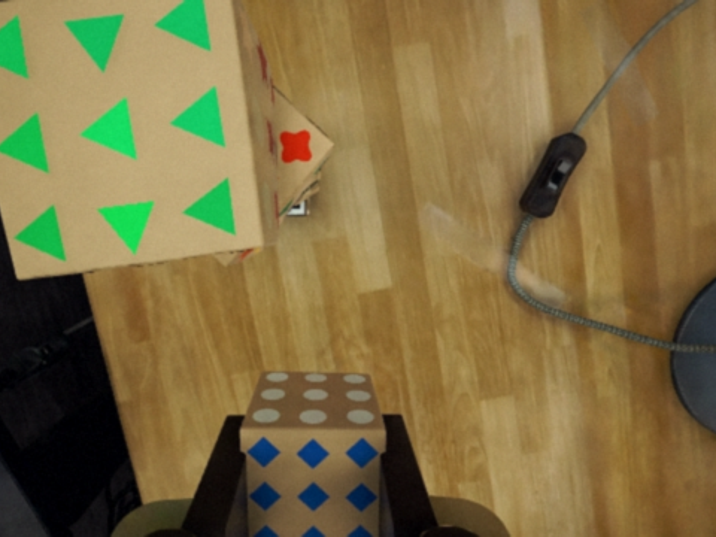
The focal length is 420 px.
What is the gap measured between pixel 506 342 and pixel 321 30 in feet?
0.877

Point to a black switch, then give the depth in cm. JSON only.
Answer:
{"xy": [540, 200], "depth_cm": 30.6}

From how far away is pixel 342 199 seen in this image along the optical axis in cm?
31.0

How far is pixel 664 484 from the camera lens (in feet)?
1.205

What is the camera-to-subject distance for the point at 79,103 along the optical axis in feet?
0.262

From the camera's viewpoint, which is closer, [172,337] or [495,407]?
[172,337]

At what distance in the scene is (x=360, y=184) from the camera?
12.19 inches

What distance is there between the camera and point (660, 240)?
1.105 feet

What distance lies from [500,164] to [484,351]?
0.141 metres

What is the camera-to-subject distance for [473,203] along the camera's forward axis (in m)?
0.320

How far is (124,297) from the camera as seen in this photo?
304 millimetres

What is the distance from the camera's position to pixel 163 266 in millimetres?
304

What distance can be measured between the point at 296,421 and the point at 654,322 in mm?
353

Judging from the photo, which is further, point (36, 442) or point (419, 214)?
point (36, 442)

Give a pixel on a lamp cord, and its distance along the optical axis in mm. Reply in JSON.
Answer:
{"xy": [564, 315], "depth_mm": 321}

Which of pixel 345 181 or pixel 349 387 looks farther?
pixel 345 181

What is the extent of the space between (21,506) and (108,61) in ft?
1.314

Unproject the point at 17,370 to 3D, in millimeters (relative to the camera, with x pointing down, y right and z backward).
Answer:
(88, -293, -334)

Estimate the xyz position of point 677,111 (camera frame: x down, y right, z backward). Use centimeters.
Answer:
(-11.3, 22.7, -32.4)

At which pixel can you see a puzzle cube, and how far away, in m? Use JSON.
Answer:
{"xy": [191, 114], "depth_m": 0.082}
